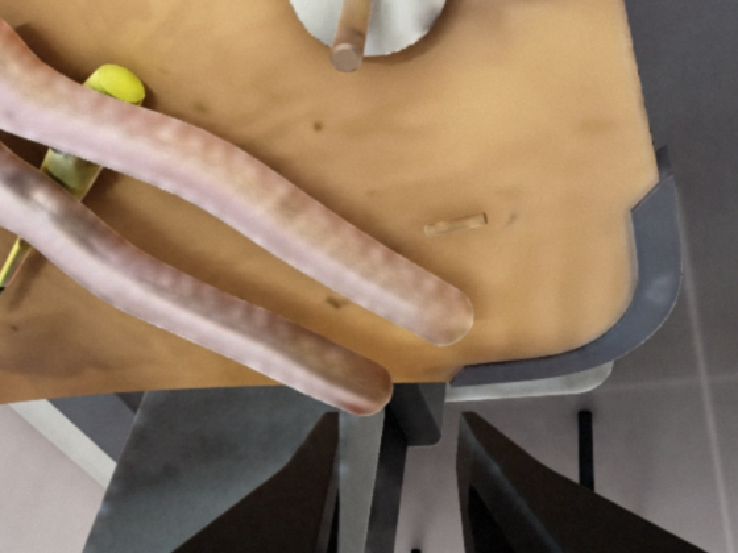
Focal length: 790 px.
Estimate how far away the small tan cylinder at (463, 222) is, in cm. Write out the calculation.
True size ≈ 1.7 cm
Edges: (425, 231), (487, 217)
Apparent size = sqrt((487 - 425)^2 + (231 - 217)^2) = 64 px
Distance = focal length * true size / apparent size = 790 * 1.7 / 64 = 21.0 cm
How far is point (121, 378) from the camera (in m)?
0.291
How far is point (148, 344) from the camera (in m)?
0.272
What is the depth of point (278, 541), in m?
0.093
